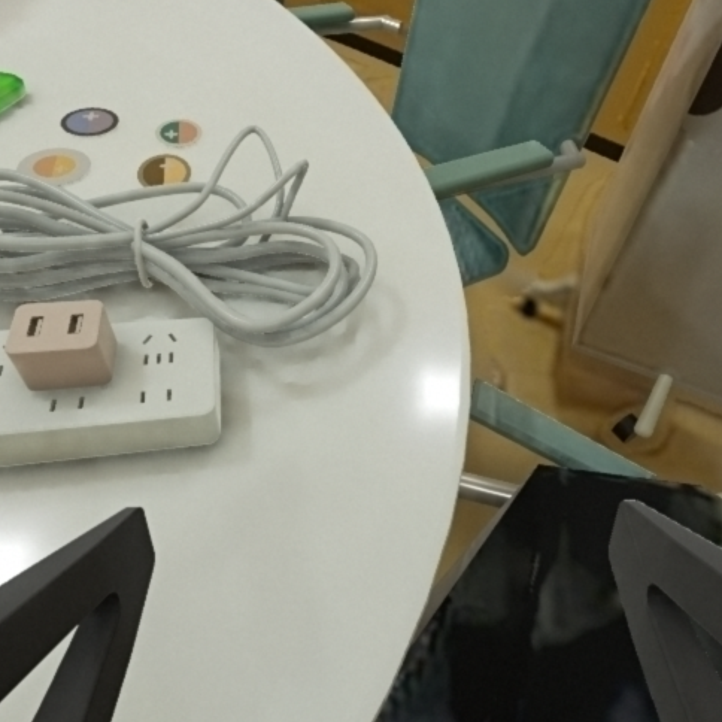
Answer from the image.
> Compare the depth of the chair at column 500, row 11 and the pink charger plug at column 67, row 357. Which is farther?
chair
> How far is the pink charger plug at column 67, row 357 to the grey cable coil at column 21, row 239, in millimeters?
99
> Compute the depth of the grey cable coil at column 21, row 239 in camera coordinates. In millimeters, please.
319
